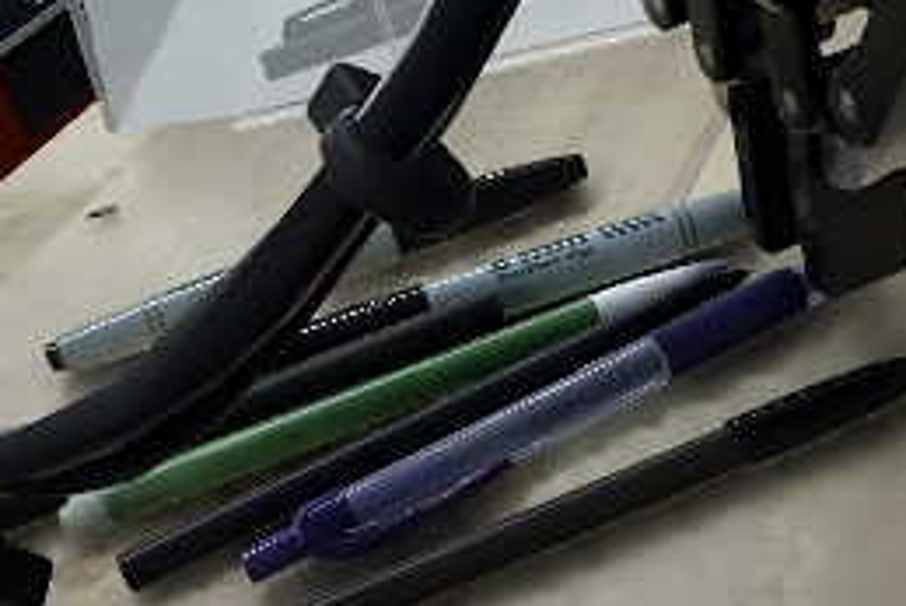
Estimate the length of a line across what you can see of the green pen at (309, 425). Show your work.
Actual size: about 14.7 cm
Endpoints: (63, 521), (730, 262)
Size in the image = sqrt((730 - 63)^2 + (521 - 262)^2) = 716 px
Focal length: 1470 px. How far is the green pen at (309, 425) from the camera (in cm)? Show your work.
Depth = focal length * actual size / size in the image = 1470 * 14.7 / 716 = 30.2 cm
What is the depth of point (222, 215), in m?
0.401
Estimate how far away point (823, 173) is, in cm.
27.2
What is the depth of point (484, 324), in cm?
31.1
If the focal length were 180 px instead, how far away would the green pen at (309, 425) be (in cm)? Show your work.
Depth = focal length * actual size / size in the image = 180 * 14.7 / 716 = 3.7 cm
